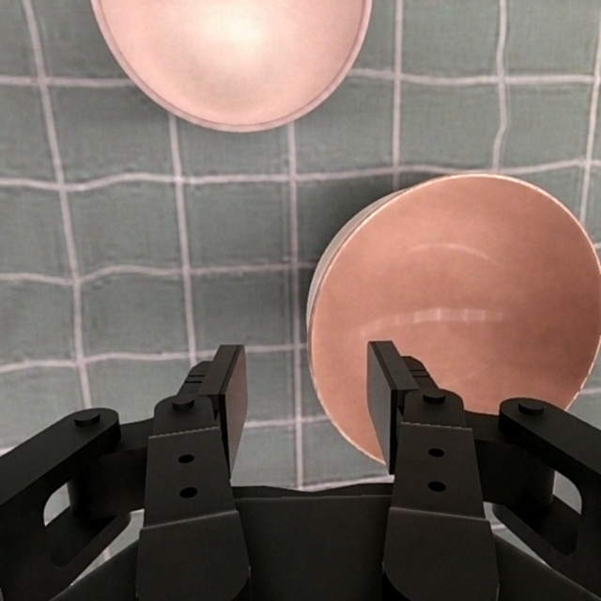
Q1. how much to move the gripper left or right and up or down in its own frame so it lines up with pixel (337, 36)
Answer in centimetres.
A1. Shift 0.9 centimetres to the right and 9.8 centimetres up.

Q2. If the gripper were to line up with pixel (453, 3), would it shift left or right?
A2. For pixel (453, 3), it's right.

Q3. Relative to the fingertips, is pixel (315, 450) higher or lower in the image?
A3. In the image, pixel (315, 450) appears lower than the fingertips.

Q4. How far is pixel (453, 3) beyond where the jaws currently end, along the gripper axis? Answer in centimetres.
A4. Roughly 10.2 centimetres.

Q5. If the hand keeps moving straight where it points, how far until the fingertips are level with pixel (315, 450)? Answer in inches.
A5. 3.6 inches ahead.

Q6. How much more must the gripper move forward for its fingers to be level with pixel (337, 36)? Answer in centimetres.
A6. About 3.2 centimetres along the axis.

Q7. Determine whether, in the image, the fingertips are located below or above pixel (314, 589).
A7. The fingertips appear above pixel (314, 589) in the image.

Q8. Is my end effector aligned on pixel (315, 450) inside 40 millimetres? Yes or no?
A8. No

